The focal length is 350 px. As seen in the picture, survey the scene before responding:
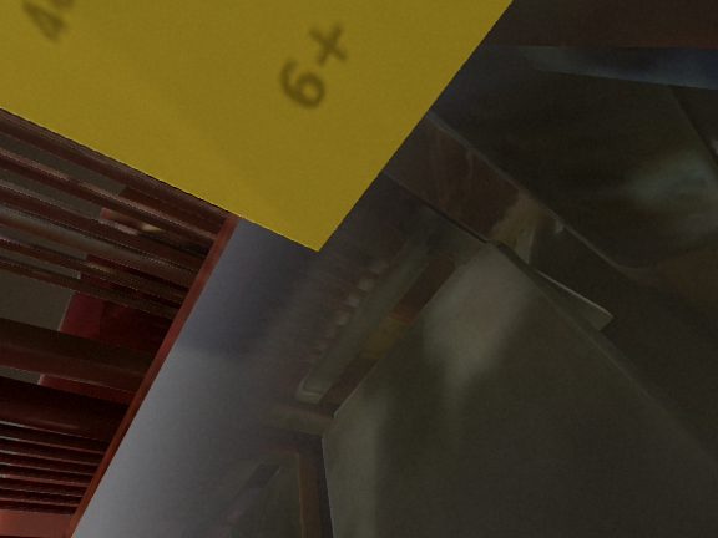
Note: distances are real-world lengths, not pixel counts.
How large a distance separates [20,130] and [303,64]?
407 mm

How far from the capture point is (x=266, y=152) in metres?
0.072

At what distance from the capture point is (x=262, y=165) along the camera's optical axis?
74 mm

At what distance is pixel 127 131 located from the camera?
2.65 inches

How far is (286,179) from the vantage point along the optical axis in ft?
0.250

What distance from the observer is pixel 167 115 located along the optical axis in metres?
0.066

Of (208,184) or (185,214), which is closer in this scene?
(208,184)

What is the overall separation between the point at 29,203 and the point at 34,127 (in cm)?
7.7

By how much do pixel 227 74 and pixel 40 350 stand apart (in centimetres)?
50.9

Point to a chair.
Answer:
(66, 356)

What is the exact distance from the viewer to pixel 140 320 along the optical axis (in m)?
0.754

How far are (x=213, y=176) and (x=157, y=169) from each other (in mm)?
10

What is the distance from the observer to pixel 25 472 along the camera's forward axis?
59.0cm

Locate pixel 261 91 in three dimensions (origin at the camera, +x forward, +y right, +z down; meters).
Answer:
(0.064, -0.018, -0.032)

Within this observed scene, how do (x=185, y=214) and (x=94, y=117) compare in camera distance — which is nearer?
(x=94, y=117)

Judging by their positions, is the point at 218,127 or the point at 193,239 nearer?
the point at 218,127

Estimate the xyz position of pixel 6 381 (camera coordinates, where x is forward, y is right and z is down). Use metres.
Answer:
(0.485, -0.461, 0.148)

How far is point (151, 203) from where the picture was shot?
2.247 feet
